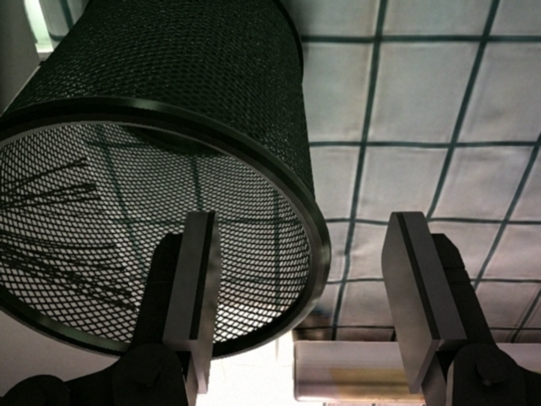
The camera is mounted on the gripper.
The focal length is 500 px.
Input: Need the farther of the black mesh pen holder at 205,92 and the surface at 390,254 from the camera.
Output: The black mesh pen holder at 205,92, it's more distant.
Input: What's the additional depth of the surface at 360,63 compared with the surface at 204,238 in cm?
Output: 7.7 cm, approximately.
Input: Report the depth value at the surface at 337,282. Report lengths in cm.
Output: Around 28.1 cm.
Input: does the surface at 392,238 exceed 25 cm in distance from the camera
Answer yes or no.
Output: No.
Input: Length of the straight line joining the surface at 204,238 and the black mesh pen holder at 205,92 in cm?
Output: roughly 9.9 cm
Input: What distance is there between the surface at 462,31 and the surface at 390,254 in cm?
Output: Somewhere around 10.2 cm.
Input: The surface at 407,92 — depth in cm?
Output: Estimated at 19.9 cm.
